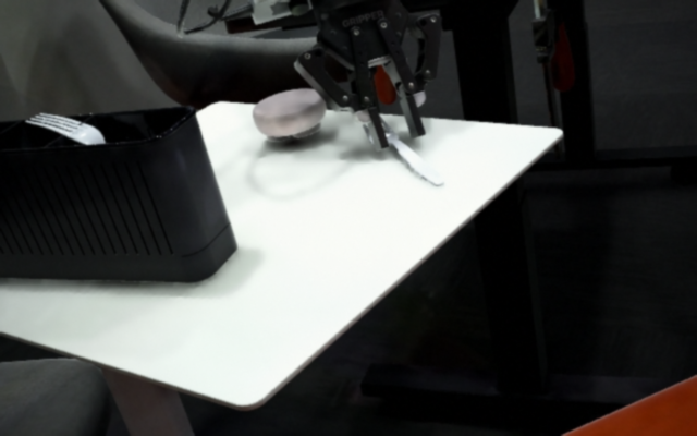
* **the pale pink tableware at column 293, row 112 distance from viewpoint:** 0.702 m
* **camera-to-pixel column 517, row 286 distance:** 1.099 m
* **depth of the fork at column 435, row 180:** 0.590 m
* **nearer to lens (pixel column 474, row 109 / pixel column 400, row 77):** pixel column 400, row 77
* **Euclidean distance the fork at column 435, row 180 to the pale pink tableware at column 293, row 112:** 0.179 m
